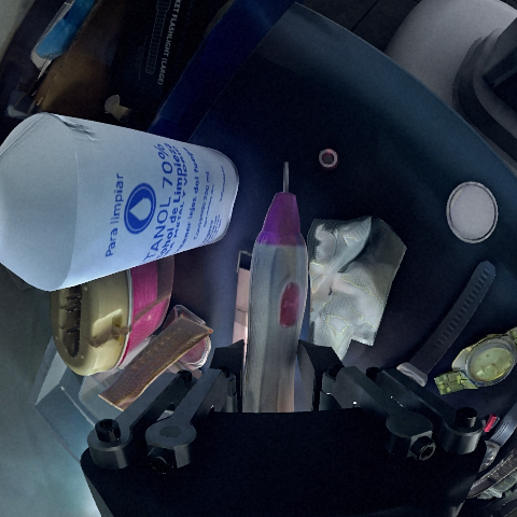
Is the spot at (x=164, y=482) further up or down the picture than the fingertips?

down

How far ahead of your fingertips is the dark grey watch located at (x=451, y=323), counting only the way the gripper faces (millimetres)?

23 millimetres

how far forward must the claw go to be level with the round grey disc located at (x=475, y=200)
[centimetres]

1.7 centimetres

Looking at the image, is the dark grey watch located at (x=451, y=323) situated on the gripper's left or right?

right

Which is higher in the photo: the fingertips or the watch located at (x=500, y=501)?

the fingertips

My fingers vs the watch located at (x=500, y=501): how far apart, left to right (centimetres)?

right by 27.1 centimetres

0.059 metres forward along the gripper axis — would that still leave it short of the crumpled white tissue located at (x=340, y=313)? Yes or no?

no

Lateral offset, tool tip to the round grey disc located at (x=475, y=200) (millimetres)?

right by 151 millimetres

